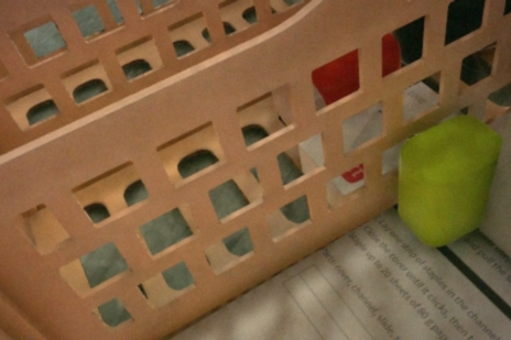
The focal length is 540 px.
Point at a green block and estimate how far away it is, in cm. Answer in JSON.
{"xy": [433, 187], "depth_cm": 14.9}
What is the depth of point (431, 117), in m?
0.164
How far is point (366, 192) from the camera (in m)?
0.174
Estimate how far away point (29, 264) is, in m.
0.125
